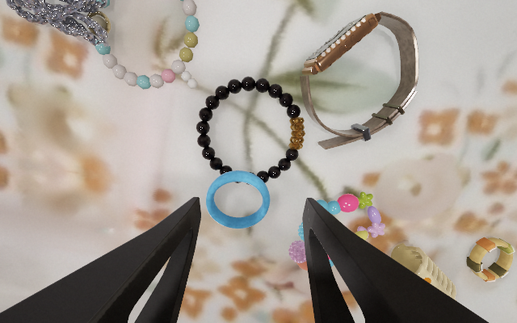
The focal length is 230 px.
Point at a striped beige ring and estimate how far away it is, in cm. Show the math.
Location: (505, 258)
Edges: (479, 277), (502, 239)
Size in the image = sqrt((502 - 479)**2 + (277 - 239)**2) = 44 px
Physical size ~ 3.0 cm
Depth = focal length * physical size / size in the image = 230 * 3.0 / 44 = 15.7 cm
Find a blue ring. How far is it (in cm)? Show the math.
Location: (238, 221)
Edges: (206, 199), (270, 199)
Size in the image = 270 - 206 = 64 px
Physical size ~ 3.8 cm
Depth = focal length * physical size / size in the image = 230 * 3.8 / 64 = 13.7 cm
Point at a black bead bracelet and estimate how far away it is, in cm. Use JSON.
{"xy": [263, 83], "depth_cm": 12.0}
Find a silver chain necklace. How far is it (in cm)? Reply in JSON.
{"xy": [46, 11], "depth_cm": 10.6}
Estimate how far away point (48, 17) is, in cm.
10.7
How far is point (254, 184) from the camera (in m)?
0.12
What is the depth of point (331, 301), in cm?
8.6
